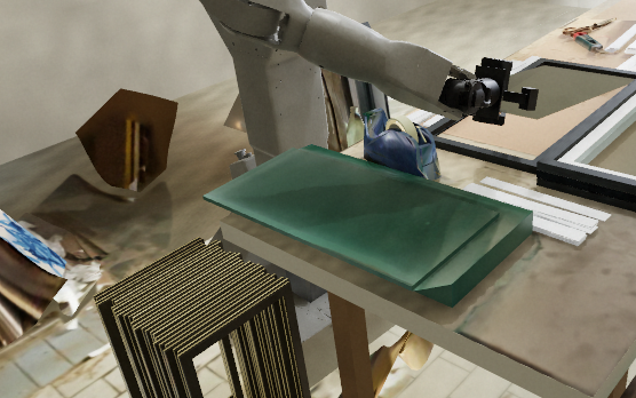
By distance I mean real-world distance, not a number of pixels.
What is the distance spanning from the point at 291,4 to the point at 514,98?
0.47 meters

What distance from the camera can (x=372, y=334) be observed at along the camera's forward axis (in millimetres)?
2181

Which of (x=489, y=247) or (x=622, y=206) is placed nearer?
(x=489, y=247)

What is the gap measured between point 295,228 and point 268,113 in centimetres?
65.8

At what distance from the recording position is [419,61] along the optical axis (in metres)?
1.21

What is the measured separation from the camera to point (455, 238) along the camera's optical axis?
110.5cm

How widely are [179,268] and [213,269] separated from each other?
0.10m

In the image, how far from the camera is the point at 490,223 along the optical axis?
1.14m

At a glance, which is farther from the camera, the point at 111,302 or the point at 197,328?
the point at 111,302

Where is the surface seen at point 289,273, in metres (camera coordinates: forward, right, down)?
(2.147, -0.090, 0.242)

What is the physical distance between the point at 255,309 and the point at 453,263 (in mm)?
633

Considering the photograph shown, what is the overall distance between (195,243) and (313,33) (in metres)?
0.82

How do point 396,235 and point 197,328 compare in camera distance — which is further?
point 197,328

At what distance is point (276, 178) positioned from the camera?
1.37 metres

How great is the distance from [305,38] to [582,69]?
0.98m

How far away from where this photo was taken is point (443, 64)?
4.009 feet

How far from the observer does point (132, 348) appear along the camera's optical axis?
1638 millimetres

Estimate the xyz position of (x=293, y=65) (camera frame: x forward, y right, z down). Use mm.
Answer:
(1760, -65, -354)

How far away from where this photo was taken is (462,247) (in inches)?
43.05

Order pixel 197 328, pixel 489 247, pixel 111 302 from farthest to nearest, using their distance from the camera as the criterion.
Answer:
1. pixel 111 302
2. pixel 197 328
3. pixel 489 247

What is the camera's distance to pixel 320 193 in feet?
4.25

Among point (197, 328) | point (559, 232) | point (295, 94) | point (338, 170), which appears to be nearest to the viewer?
point (559, 232)

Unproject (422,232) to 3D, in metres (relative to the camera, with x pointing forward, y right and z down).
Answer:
(1.132, 0.180, 0.058)
